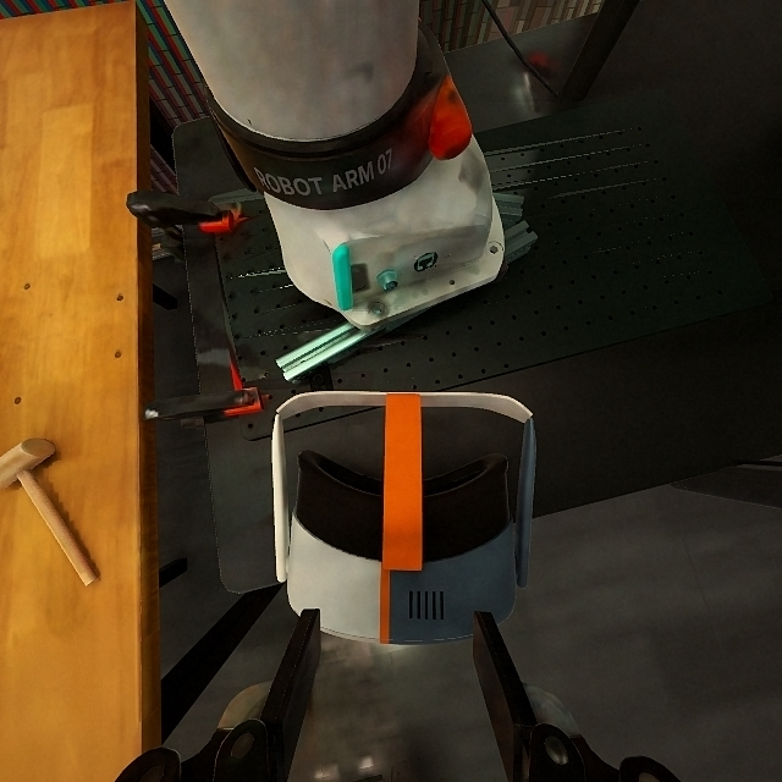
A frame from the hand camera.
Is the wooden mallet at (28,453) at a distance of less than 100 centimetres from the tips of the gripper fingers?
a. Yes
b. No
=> a. Yes
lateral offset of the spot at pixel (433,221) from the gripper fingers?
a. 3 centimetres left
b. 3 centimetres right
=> b. 3 centimetres right
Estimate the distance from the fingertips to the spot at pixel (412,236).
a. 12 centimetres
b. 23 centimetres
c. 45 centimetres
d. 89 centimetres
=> b. 23 centimetres
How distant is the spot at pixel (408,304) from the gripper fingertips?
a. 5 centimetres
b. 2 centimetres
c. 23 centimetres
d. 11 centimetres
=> c. 23 centimetres
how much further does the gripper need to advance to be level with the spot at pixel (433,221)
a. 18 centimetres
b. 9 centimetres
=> b. 9 centimetres
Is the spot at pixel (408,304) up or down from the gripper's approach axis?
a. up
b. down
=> a. up
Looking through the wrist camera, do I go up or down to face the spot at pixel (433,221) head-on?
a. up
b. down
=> a. up
